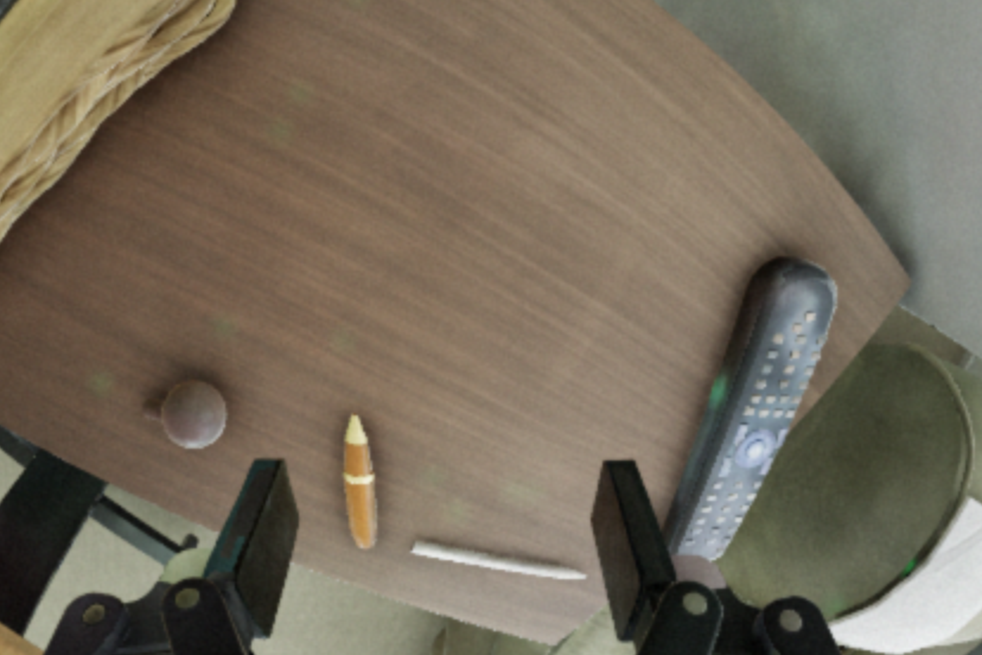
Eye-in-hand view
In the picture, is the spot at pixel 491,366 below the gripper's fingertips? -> No.
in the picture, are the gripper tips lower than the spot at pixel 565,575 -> No.
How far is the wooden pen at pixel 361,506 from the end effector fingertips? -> 0.191m.
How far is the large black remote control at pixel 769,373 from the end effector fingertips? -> 0.212m.
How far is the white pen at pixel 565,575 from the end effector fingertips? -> 0.265m.
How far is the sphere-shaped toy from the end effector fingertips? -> 0.173m.
